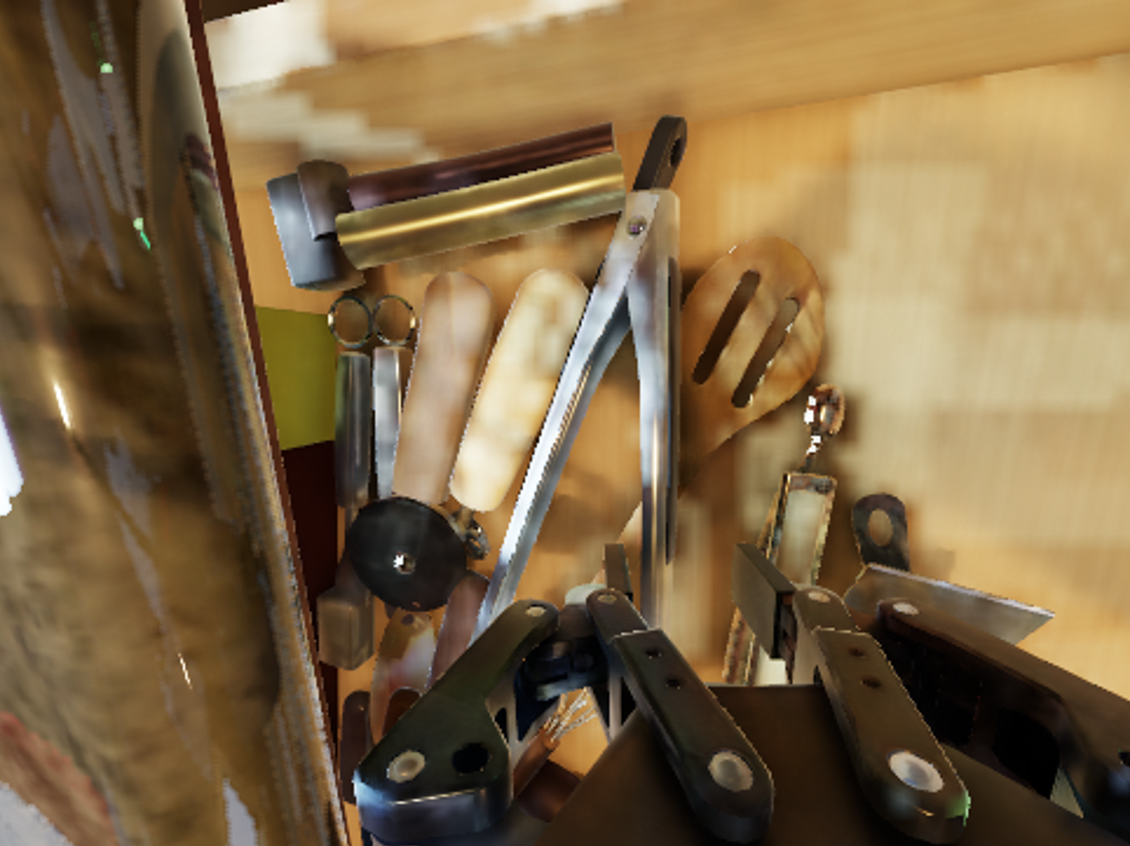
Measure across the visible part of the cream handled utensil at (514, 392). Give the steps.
Real size ≈ 12.7 cm
Edge pixels: (465, 531), (559, 269)
Size in pixels = √((559 − 465)² + (531 − 269)²) = 278 px
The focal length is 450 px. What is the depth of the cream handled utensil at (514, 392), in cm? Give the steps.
Distance from the camera = focal length × real size / size in pixels = 450 × 12.7 / 278 = 20.6 cm
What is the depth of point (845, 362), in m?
0.17
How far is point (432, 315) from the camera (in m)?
0.19
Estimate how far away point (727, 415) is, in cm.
18.1
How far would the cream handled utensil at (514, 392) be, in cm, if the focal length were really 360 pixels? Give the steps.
Distance from the camera = focal length × real size / size in pixels = 360 × 12.7 / 278 = 16.4 cm
